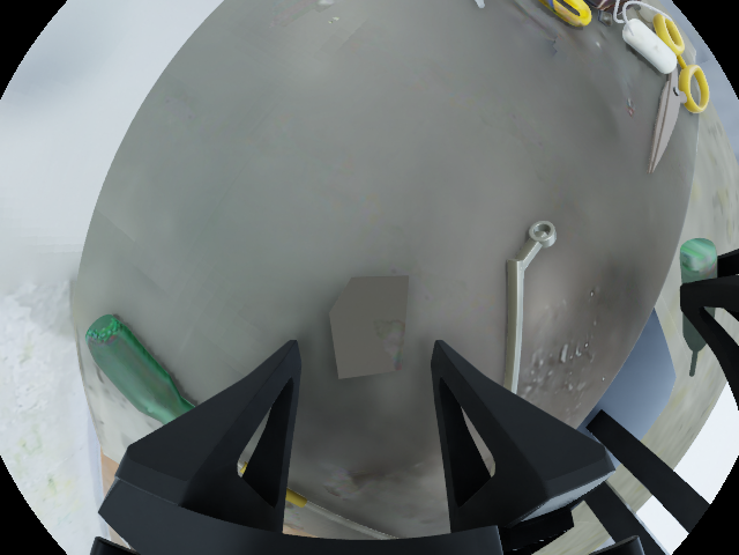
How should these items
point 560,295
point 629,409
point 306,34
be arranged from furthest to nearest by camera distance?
point 629,409, point 560,295, point 306,34

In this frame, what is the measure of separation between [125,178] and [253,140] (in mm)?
82

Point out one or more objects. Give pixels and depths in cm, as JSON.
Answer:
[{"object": "small green screwdriver", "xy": [686, 261], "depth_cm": 6.7}, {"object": "ring spanner", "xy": [513, 343], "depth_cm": 12.6}, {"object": "yellow handled shears", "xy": [657, 142], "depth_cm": 11.3}]

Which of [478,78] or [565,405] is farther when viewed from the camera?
[565,405]

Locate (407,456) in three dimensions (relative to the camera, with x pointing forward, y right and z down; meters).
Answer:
(0.147, 0.023, 0.108)

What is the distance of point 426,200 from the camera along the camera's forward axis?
0.12 metres

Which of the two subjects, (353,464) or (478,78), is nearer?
(478,78)

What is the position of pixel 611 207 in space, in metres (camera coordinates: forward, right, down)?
(0.125, 0.149, -0.043)

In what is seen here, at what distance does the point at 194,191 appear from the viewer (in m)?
0.12

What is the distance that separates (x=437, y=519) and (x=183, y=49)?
0.36 m

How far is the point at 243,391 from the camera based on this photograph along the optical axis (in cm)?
6.4

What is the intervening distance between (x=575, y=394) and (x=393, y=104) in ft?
0.68

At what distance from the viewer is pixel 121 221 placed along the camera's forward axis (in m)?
0.12

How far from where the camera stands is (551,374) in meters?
0.14

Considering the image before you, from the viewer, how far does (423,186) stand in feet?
0.40

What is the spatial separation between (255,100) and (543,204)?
15.6 centimetres

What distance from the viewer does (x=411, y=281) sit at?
0.13 metres

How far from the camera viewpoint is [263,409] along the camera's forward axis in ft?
0.22
